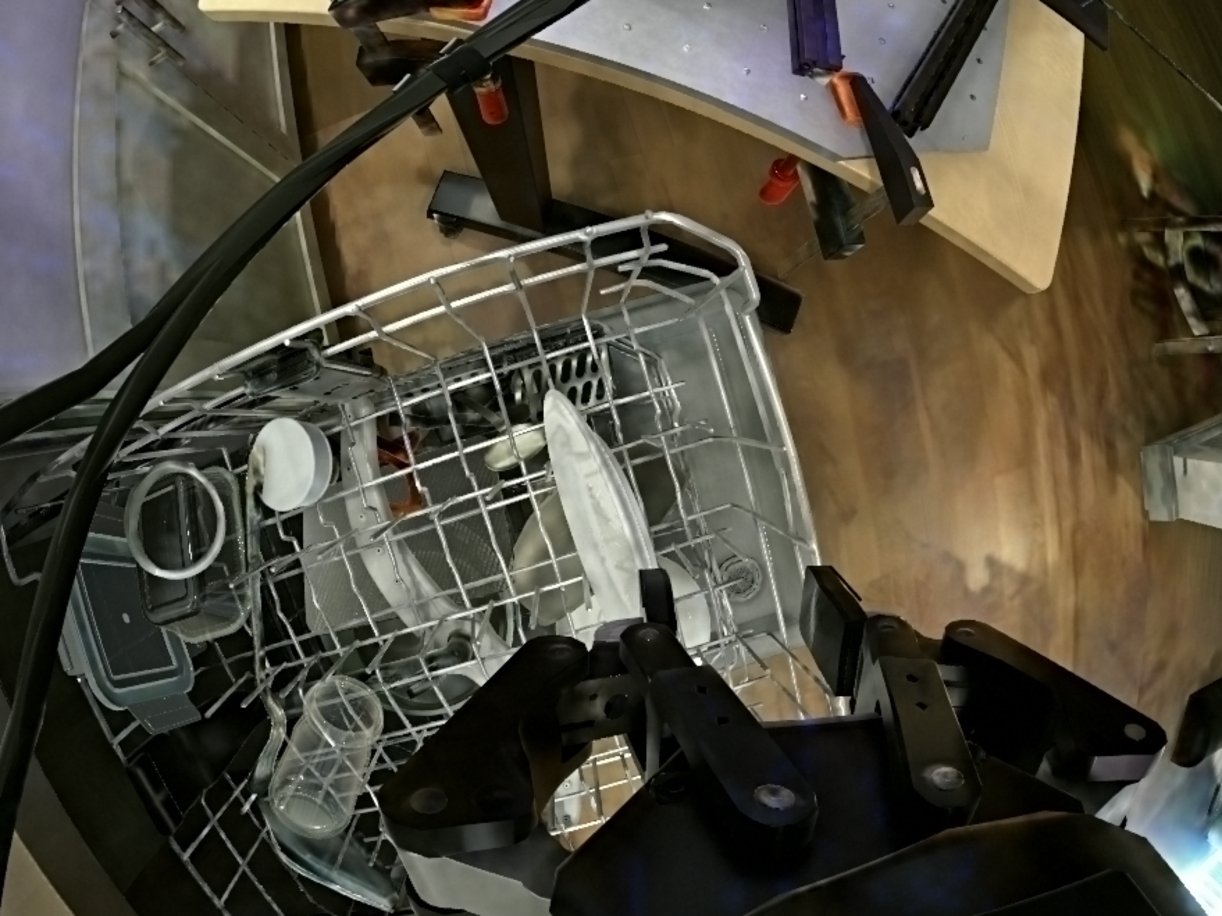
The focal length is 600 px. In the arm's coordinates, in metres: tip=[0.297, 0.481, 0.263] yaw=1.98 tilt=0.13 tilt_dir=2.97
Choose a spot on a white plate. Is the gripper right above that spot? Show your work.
White plate: at (620, 546)
Going straight down, the gripper lands at: (634, 477)
Offset right in the image ~ -0.019 m
Offset up in the image ~ -0.030 m
Image right, in the arm's axes = (cos(yaw), sin(yaw)) = (cos(1.98), sin(1.98)) = (-0.398, 0.917)
Image up, in the arm's axes = (-sin(yaw), cos(yaw)) = (-0.917, -0.398)
Move = offset right * image right + offset up * image up = -0.019 * (-0.398, 0.917) + (-0.030) * (-0.917, -0.398) = (0.035, -0.005) m
New position = tip + move = (0.297, 0.481) + (0.035, -0.005) = (0.332, 0.476) m
Distance to move = sqrt(0.035**2 + (-0.005)**2) = 0.035 m
Lined up (within 0.02 m)? 0.035 >= 0.02, so no
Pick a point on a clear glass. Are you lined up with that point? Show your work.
Clear glass: at (314, 783)
Going straight down, the gripper lands at: (634, 477)
Offset right in the image ~ -0.229 m
Offset up in the image ~ -0.176 m
Image right, in the arm's axes = (cos(yaw), sin(yaw)) = (cos(1.98), sin(1.98)) = (-0.398, 0.917)
Image up, in the arm's axes = (-sin(yaw), cos(yaw)) = (-0.917, -0.398)
Move = offset right * image right + offset up * image up = -0.229 * (-0.398, 0.917) + (-0.176) * (-0.917, -0.398) = (0.253, -0.140) m
New position = tip + move = (0.297, 0.481) + (0.253, -0.140) = (0.550, 0.341) m
Distance to move = sqrt(0.253**2 + (-0.140)**2) = 0.289 m
Lined up (within 0.02 m)? 0.289 >= 0.02, so no
